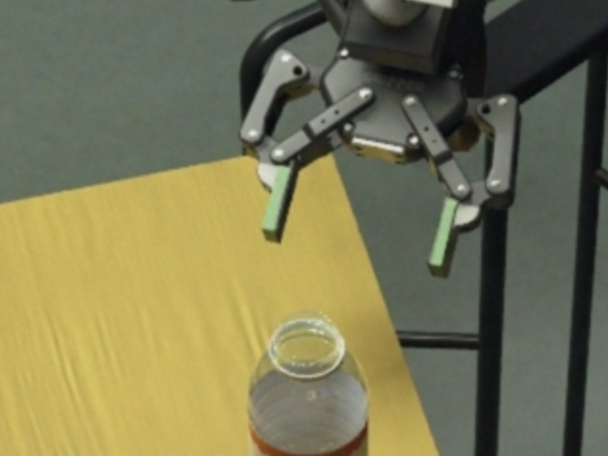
**Question:** What distance separates the clear plastic bottle near (297, 420) from the camera?
**Answer:** 1.94 m

**Question:** what depth is the point at (199, 179) at
**Answer:** 2.27 m

**Question:** Checking: how far is the point at (543, 4) from my camera right now?
**Answer:** 2.45 m

**Question:** Distance, the clear plastic bottle near (297, 420) to the point at (110, 395)?
**Answer:** 0.25 m

**Question:** How far off is the point at (206, 385) from whoever took this picture?
**Answer:** 2.16 m

**Question:** How far is the point at (102, 193) from me, looking through this camera?
**Answer:** 2.27 m

**Question:** farther from camera: the point at (364, 270) or the point at (208, 29)?
**Answer:** The point at (208, 29)

